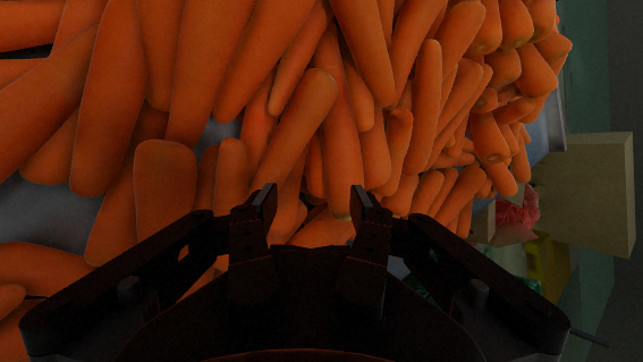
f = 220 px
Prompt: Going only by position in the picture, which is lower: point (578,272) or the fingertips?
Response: point (578,272)

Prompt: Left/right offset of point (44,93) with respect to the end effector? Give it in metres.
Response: left by 0.20 metres

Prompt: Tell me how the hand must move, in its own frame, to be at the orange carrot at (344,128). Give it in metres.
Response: right by 0.03 metres / up by 0.04 metres / forward by 0.08 metres

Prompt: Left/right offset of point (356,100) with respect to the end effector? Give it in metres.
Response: right by 0.04 metres

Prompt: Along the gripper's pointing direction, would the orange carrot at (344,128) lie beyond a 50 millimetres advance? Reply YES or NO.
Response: YES

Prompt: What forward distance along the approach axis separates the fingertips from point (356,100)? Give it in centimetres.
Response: roughly 10 centimetres

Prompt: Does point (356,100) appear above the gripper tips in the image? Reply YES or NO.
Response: YES

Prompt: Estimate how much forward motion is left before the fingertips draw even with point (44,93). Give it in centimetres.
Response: roughly 3 centimetres

